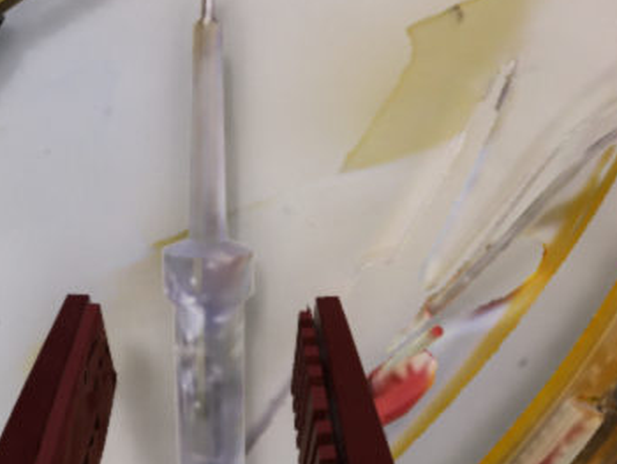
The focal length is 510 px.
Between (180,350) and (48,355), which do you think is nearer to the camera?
(48,355)

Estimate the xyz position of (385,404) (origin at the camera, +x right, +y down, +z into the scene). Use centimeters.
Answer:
(1.6, 3.6, 10.1)

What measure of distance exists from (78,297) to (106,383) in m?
0.02

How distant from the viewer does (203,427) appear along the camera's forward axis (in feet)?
0.30

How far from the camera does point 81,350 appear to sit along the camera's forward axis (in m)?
0.07

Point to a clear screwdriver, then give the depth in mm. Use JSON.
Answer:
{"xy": [205, 387], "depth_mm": 89}

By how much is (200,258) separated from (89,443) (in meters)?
0.04

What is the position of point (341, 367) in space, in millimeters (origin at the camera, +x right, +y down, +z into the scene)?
(5, 19, 71)

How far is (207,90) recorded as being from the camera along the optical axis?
0.09 meters

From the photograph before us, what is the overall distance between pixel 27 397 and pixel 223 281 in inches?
1.51

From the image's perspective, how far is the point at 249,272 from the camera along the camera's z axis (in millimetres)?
91

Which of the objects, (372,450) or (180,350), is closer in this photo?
(372,450)

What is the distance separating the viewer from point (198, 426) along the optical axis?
0.297ft

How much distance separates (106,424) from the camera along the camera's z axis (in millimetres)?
79

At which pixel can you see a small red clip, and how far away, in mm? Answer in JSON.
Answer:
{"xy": [408, 383], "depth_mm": 100}

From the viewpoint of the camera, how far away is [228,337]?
90mm

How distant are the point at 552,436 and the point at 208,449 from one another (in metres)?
0.06

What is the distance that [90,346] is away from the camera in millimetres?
72

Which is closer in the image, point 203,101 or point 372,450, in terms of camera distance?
point 372,450
